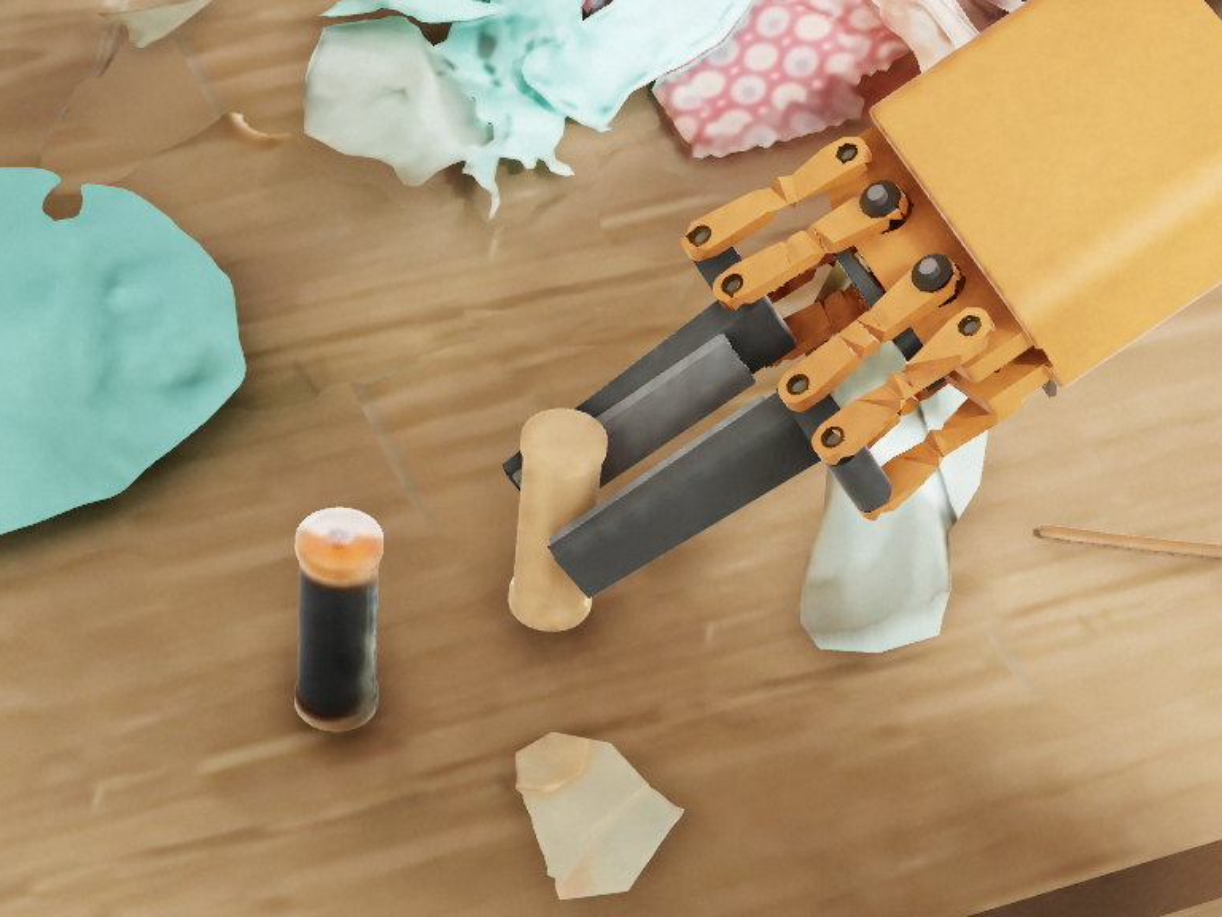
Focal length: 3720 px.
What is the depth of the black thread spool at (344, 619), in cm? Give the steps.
Actual size ≈ 1.9 cm
Endpoints: (299, 619), (376, 620)
Size in the image = √((376 − 299)² + (620 − 619)²) = 77 px
Depth = focal length × actual size ÷ size in the image = 3720 × 1.9 ÷ 77 = 91.8 cm
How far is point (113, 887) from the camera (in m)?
0.876
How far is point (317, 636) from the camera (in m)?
0.893
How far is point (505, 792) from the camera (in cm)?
90.7
